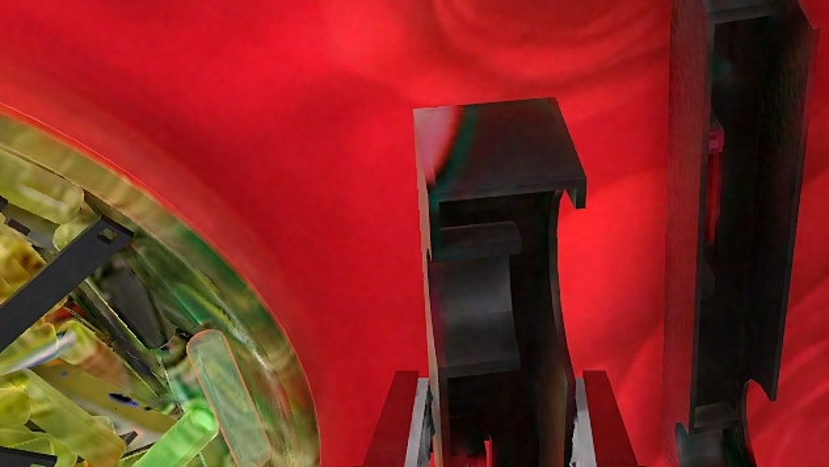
Q: wrist view, how much up or down to line the jaws with the retaining strip seen at (20, 314)? In centimetres, please. Tell me briefly.
A: 1 cm up relative to the gripper axis.
Q: How far is the small green level vial seen at (247, 442) beyond where the jaws currently end, along the gripper axis? In centimetres, please. Tell me briefly.
A: That'd be 4 cm.
Q: How far do I need to slide sideways to line up with the retaining strip seen at (20, 314)? In centimetres, please. Tell me briefly.
A: Probably 10 cm to the left.
Q: How far must I translate sideways so my jaws align with the small green level vial seen at (247, 442)? In centimetres, please. Tell me briefly.
A: It comes to 6 cm to the left.
